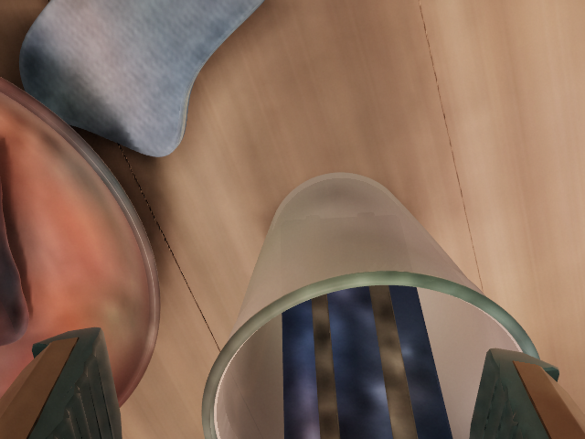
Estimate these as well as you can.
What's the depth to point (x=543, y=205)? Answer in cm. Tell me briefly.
That's 28.6 cm.
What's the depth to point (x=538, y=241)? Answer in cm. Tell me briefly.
That's 29.5 cm.
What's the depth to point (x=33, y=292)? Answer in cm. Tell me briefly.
That's 29.3 cm.
